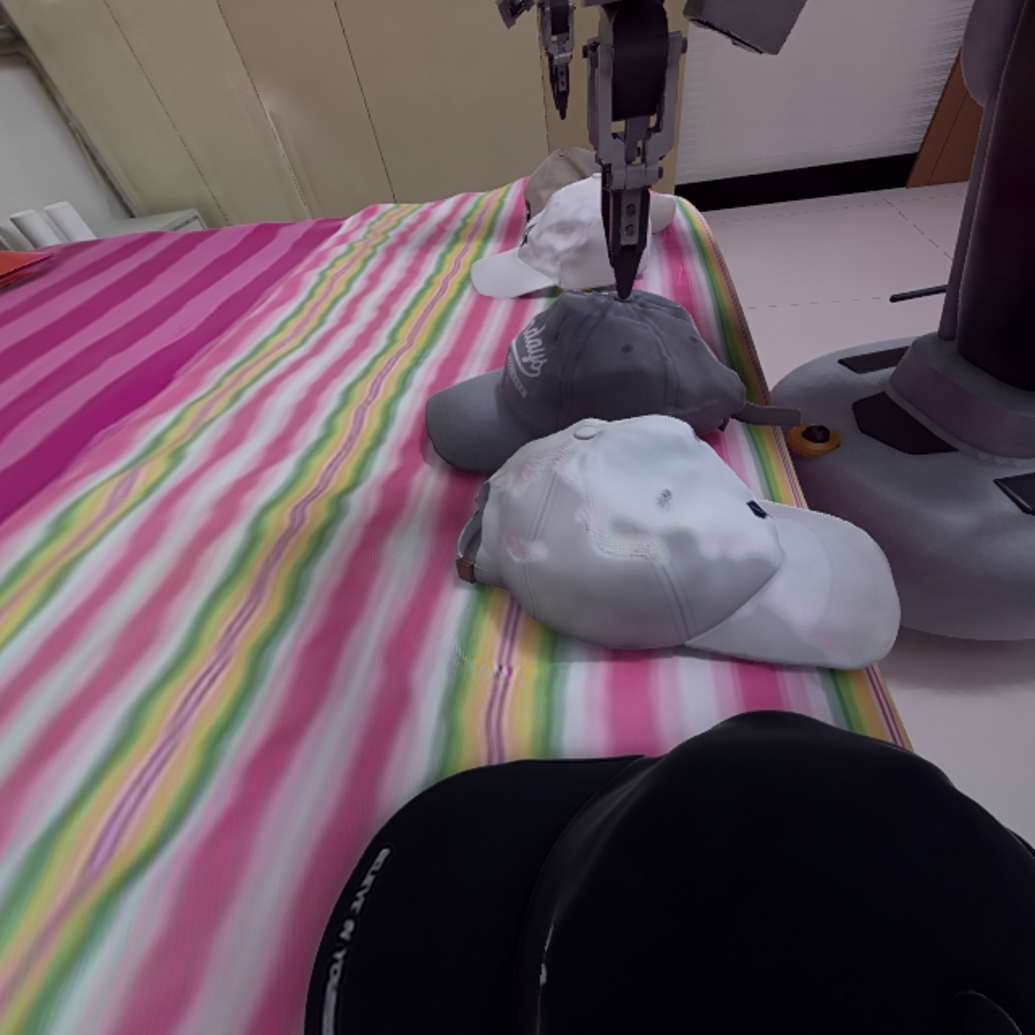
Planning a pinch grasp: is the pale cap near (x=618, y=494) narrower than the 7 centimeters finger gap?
nope
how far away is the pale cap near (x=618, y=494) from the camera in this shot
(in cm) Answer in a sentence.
The camera is 24.9 centimeters from the pale cap near (x=618, y=494).
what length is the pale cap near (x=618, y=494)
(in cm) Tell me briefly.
Roughly 27.2 centimeters at its longest.
